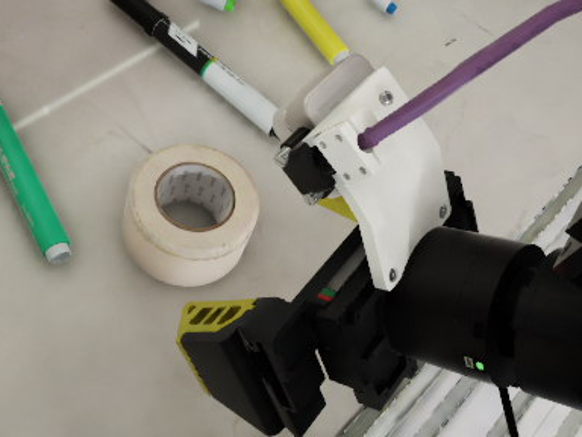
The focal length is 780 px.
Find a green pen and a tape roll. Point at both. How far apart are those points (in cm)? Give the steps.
Green pen: pixel (28, 201), depth ≈ 41.0 cm
Tape roll: pixel (222, 193), depth ≈ 43.3 cm
Difference in the image plane ≈ 9.9 cm
Depth difference = 43.3 − 41.0 = 2.3 cm
Total distance = √(difference in the image plane² + depth difference²) = √(9.9² + 2.3²) = 10.2 cm
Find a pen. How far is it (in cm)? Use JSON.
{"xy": [235, 93], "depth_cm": 48.5}
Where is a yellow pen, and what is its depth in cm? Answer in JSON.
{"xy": [317, 29], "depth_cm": 53.3}
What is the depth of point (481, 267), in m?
0.292
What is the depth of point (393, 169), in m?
0.297
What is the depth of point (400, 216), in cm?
29.9
